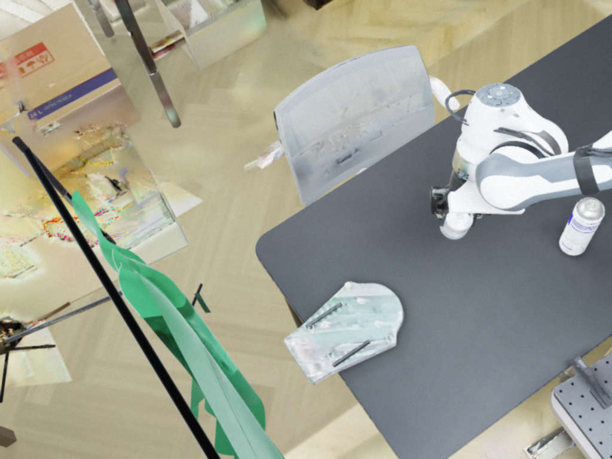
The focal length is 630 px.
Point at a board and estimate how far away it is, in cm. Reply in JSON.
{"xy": [369, 306], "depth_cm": 145.2}
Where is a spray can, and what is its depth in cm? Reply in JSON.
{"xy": [582, 232], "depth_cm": 136.8}
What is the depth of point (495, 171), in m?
0.978
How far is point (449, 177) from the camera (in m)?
1.617
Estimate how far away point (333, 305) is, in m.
1.465
